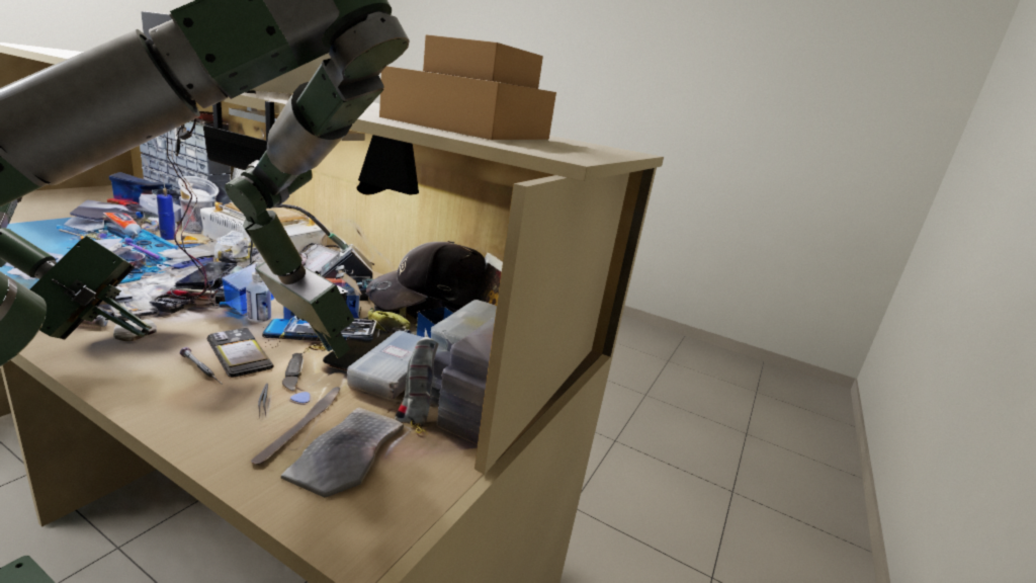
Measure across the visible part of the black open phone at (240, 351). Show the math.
Real span ≈ 8.1 cm
Edge pixels: (220, 363), (257, 342)
Span in the image = √((257 - 220)² + (363 - 342)²) = 43 px
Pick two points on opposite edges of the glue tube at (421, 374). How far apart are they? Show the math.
Real span ≈ 14.3 cm
Edge pixels: (409, 422), (431, 339)
Span in the image = √((431 - 409)² + (422 - 339)²) = 86 px
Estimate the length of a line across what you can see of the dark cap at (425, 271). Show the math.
Real span ≈ 14.4 cm
Edge pixels: (425, 242), (425, 304)
Span in the image = 304 - 242 = 62 px
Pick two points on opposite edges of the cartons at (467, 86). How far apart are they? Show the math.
Real span ≈ 15.2 cm
Edge pixels: (461, 133), (475, 40)
Span in the image = √((475 - 461)² + (133 - 40)²) = 94 px
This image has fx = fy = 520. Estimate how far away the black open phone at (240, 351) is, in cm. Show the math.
Distance from the camera = focal length × real span / span in the image = 520 × 8.1 / 43 = 98.0 cm
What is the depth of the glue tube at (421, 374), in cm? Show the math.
Distance from the camera = focal length × real span / span in the image = 520 × 14.3 / 86 = 86.5 cm
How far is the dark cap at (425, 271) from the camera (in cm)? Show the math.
Distance from the camera = focal length × real span / span in the image = 520 × 14.4 / 62 = 120.8 cm
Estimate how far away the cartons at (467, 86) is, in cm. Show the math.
Distance from the camera = focal length × real span / span in the image = 520 × 15.2 / 94 = 84.1 cm
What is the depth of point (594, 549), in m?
1.630
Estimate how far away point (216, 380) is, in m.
0.878
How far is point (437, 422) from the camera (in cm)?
84.4
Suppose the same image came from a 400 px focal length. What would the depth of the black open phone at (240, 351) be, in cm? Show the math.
Distance from the camera = focal length × real span / span in the image = 400 × 8.1 / 43 = 75.3 cm
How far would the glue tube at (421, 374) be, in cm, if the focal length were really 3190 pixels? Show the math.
Distance from the camera = focal length × real span / span in the image = 3190 × 14.3 / 86 = 530.4 cm
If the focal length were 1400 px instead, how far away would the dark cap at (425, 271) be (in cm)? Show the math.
Distance from the camera = focal length × real span / span in the image = 1400 × 14.4 / 62 = 325.2 cm
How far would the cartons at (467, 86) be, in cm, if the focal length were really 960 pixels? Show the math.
Distance from the camera = focal length × real span / span in the image = 960 × 15.2 / 94 = 155.2 cm
